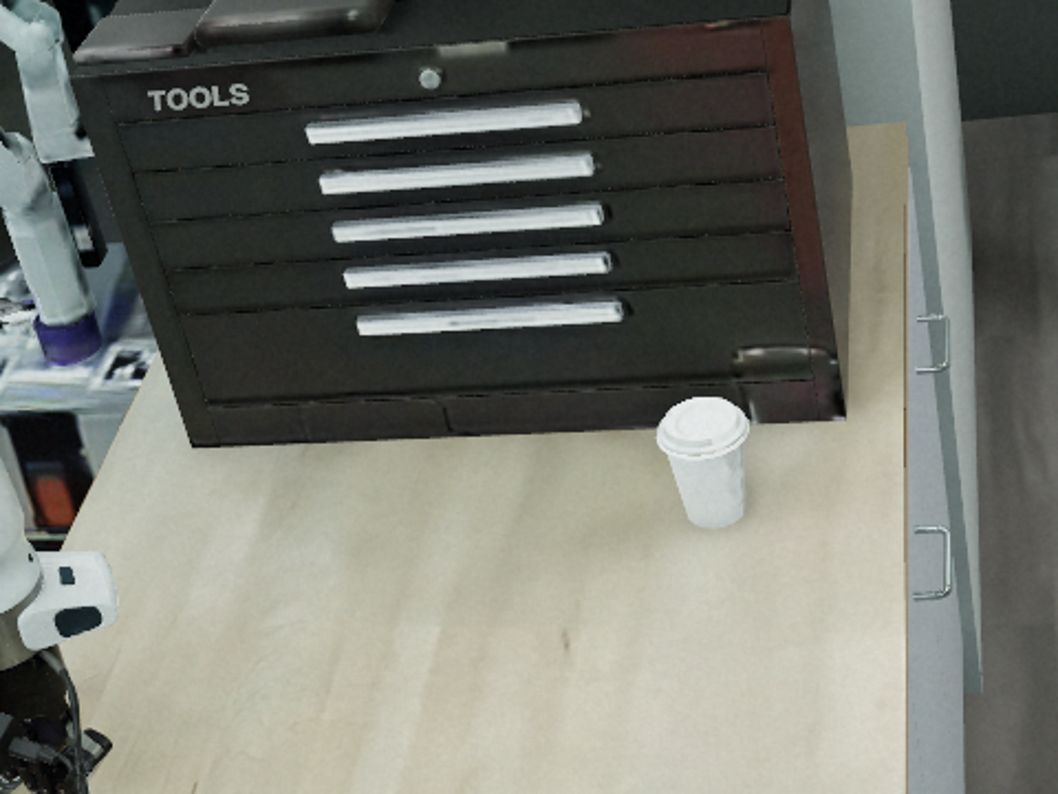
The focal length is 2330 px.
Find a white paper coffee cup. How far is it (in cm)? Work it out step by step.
Position in the image: (721, 475)
Edge pixels: (681, 493), (744, 482)
Size in the image = √((744 − 681)² + (493 − 482)²) = 64 px
True size ≈ 5.7 cm
Distance = focal length × true size ÷ size in the image = 2330 × 5.7 ÷ 64 = 207.5 cm
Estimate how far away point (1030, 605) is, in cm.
326.0
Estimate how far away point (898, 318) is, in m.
2.317
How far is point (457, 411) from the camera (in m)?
2.262
